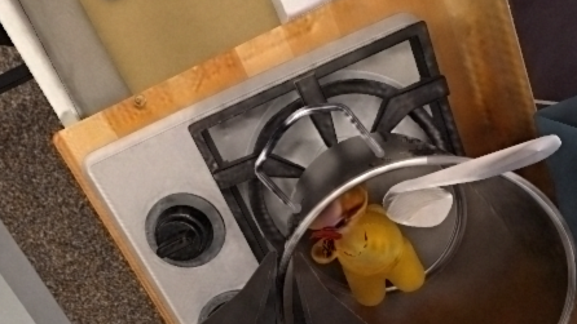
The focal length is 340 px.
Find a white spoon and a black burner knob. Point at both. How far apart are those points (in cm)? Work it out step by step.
White spoon: at (405, 203), depth ≈ 15.8 cm
Black burner knob: at (192, 231), depth ≈ 19.6 cm
Difference across the image ≈ 11.0 cm
Depth difference = 19.6 - 15.8 = 3.8 cm
Total distance = √(difference across the image² + depth difference²) = √(11.0² + 3.8²) = 11.6 cm
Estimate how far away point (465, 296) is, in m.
0.150
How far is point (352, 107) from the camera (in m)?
0.200
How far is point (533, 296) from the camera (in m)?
0.119
